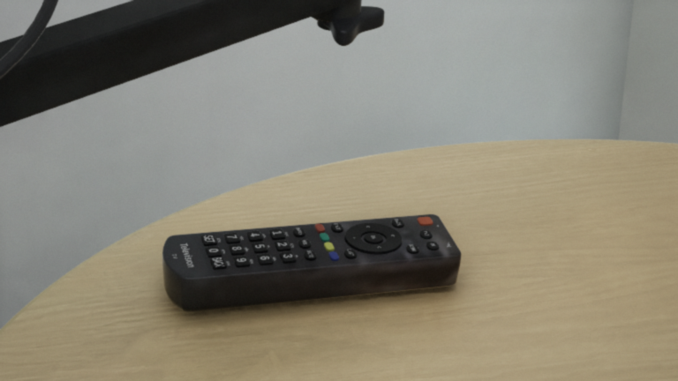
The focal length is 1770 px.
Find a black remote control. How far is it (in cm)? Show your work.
Pixel: (300, 257)
Edge pixels: (163, 275), (459, 250)
Size in pixels = √((459 − 163)² + (275 − 250)²) = 297 px
Actual size ≈ 16.1 cm
Distance = focal length × actual size ÷ size in pixels = 1770 × 16.1 ÷ 297 = 95.9 cm
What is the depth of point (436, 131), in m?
1.49
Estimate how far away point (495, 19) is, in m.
1.47
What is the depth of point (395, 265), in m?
0.94
